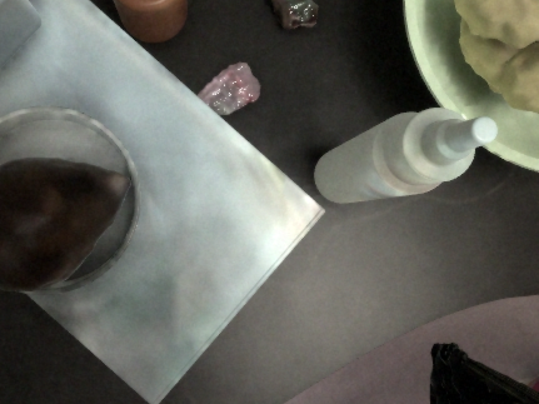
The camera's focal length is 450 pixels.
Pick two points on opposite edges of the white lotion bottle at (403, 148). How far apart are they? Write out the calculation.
Real span ~ 3.5 cm
Endpoints: (388, 118), (424, 192)
Span in pixels = sqrt((424 - 388)**2 + (192 - 118)**2) = 82 px
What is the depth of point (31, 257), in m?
0.13
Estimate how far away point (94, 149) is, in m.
0.17
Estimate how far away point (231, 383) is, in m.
0.29
